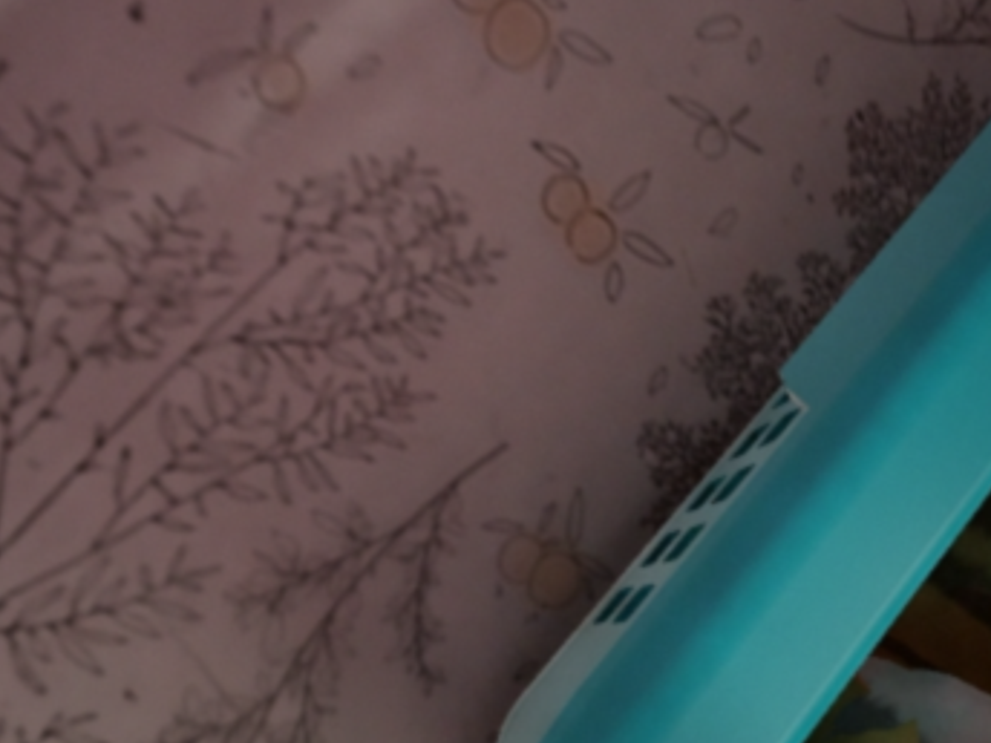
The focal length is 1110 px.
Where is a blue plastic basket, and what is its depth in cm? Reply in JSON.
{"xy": [963, 277], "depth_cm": 9.5}
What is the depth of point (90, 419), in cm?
16.6
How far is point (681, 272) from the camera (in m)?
0.202
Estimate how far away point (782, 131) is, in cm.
21.0
